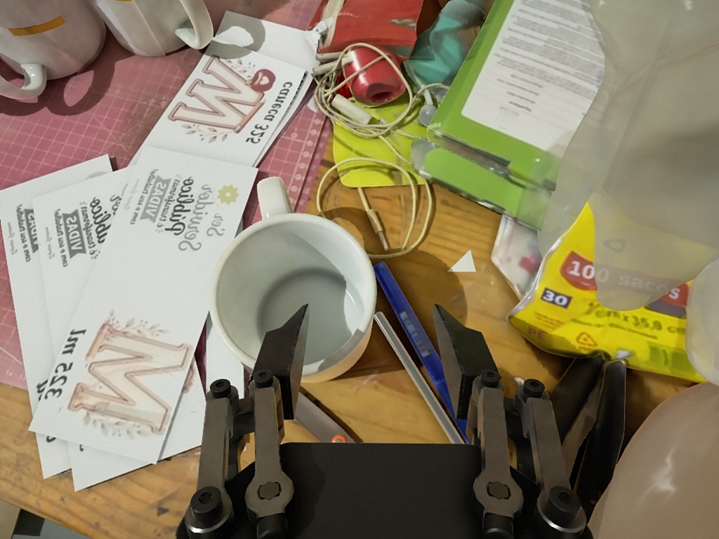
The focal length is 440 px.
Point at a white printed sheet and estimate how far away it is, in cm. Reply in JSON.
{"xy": [91, 400], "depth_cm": 28.5}
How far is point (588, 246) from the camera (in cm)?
27.7
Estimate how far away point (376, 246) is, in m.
0.325
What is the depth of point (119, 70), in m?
0.366
